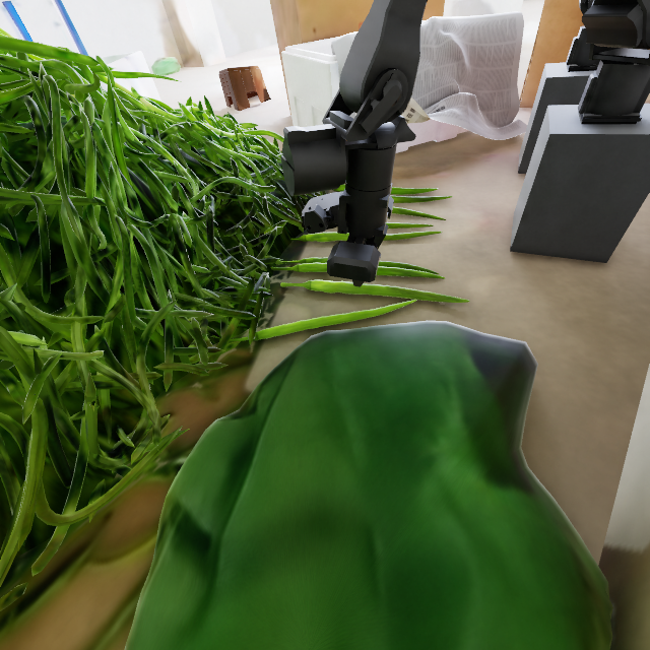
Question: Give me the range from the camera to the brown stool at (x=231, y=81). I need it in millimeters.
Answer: 1479 millimeters

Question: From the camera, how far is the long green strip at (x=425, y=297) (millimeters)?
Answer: 504 millimeters

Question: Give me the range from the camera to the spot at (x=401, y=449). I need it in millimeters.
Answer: 273 millimeters

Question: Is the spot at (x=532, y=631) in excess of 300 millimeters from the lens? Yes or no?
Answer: No

